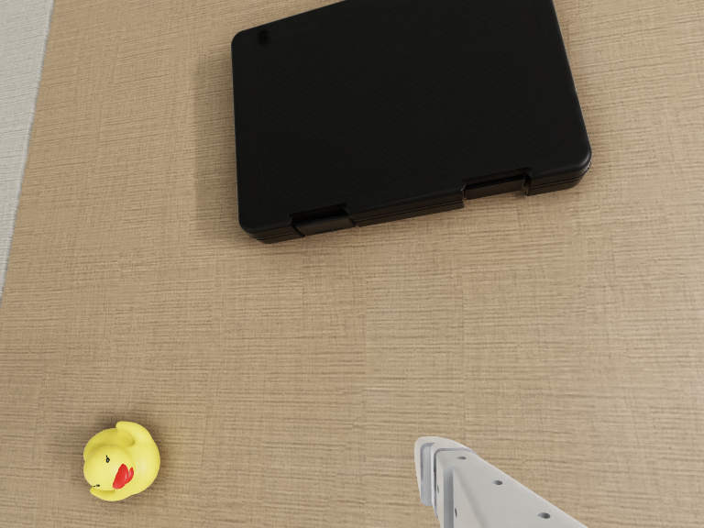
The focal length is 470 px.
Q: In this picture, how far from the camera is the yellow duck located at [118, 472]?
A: 19.6 cm
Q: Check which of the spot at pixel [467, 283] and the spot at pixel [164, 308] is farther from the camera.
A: the spot at pixel [164, 308]
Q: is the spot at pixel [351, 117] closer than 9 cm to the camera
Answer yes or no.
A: no
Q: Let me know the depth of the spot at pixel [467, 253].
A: 20.3 cm
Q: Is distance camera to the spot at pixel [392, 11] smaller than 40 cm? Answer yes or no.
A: yes
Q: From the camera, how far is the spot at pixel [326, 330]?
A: 21.1 cm
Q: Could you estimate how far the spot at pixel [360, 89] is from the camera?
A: 21.1 cm
